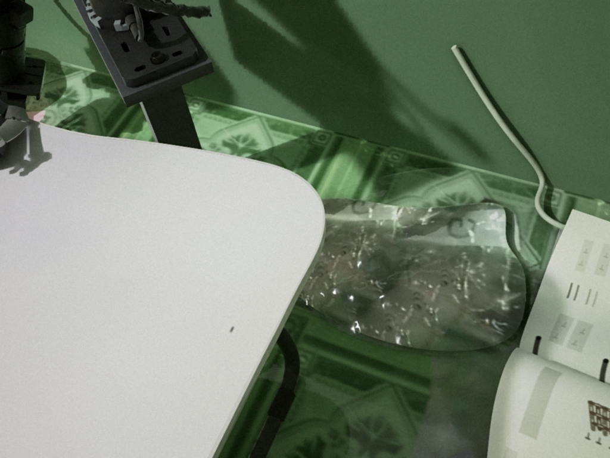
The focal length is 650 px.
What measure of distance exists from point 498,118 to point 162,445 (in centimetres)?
51.8

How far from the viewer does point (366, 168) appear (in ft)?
2.767

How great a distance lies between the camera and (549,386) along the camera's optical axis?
23.46 inches

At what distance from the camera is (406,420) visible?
65.3 centimetres

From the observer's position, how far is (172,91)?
0.687m

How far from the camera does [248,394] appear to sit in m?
0.422

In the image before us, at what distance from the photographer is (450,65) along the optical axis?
0.715 meters

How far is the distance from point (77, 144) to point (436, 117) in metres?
0.428

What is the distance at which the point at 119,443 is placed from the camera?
40.1 cm

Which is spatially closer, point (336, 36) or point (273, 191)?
point (273, 191)

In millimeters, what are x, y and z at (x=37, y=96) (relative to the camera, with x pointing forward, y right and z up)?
(805, -332, 164)

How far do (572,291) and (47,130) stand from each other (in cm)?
55.1

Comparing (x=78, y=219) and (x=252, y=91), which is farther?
(x=252, y=91)

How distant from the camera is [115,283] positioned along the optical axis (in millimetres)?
468

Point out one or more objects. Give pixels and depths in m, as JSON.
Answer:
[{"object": "white cord", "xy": [466, 70], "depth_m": 0.698}, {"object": "clear plastic bag", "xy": [404, 279], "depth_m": 0.705}]

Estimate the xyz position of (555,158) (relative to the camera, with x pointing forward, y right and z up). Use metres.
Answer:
(0.760, 0.293, 0.082)

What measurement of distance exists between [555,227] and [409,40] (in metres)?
0.279

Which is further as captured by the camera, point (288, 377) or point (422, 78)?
point (422, 78)
